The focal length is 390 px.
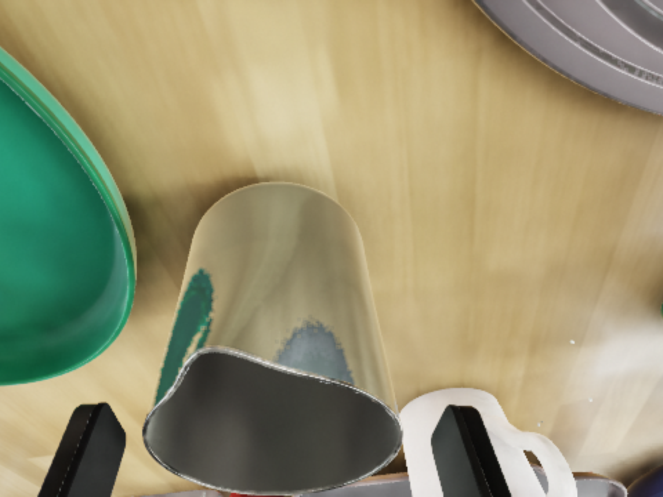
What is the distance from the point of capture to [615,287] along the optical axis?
0.20 metres

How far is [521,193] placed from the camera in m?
0.16

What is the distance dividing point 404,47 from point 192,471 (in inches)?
5.65

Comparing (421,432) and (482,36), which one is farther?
(421,432)

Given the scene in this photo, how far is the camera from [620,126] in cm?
14.8

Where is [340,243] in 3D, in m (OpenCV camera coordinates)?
(0.002, -0.002, 0.125)

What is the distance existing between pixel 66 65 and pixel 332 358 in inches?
4.72

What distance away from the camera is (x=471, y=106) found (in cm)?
13.7

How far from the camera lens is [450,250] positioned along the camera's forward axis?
17.8 cm

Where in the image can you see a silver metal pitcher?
(318,406)

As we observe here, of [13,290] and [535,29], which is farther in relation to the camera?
[13,290]

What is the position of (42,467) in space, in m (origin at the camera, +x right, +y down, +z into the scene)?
(-0.232, 0.175, 0.286)

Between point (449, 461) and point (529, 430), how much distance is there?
0.23 m

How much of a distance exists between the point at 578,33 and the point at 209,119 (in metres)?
0.11

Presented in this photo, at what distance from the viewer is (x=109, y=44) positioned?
111 mm

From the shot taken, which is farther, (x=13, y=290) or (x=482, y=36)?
(x=13, y=290)

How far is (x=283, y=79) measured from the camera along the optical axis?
0.12 metres

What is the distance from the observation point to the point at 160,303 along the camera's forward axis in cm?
18.2
